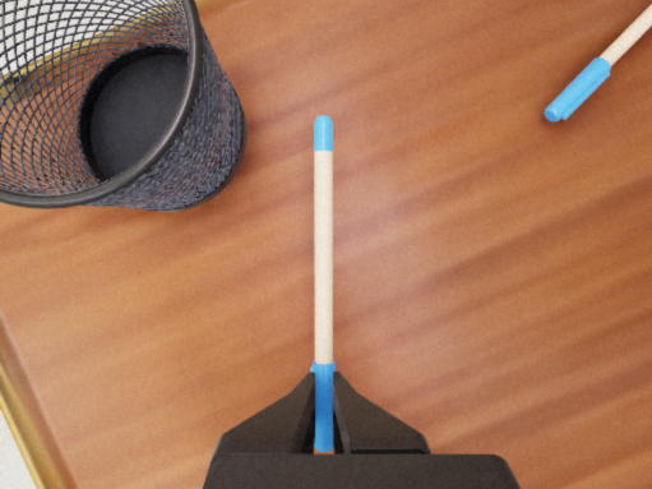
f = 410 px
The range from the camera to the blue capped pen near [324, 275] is 170 millimetres.
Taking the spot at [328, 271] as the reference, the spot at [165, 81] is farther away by 42 millimetres.
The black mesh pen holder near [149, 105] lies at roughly 213 millimetres from the camera.
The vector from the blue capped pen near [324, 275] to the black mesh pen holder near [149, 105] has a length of 131 millimetres.
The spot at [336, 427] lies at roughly 158 millimetres from the camera.
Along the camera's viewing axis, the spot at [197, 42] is 118 millimetres out.
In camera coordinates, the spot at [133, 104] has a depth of 213 millimetres.
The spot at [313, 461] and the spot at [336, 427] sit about 67 millimetres from each other.
